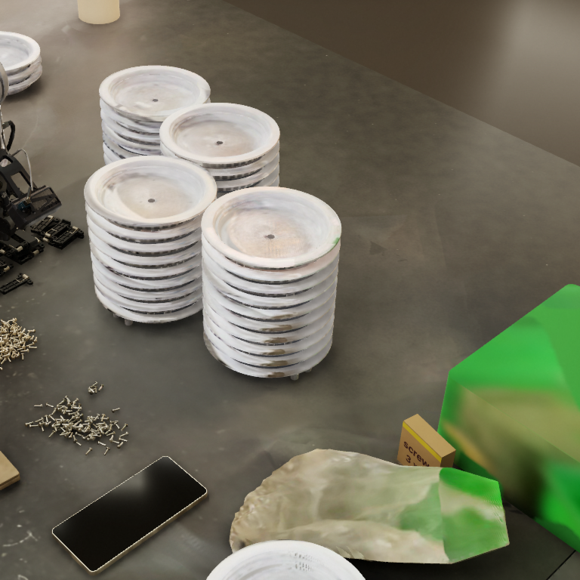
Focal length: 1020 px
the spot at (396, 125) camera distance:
1.93 metres.
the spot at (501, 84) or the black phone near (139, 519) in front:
The black phone near (139, 519).
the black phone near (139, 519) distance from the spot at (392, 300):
0.54 metres.
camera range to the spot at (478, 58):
2.18 metres.
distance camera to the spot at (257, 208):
1.35 metres.
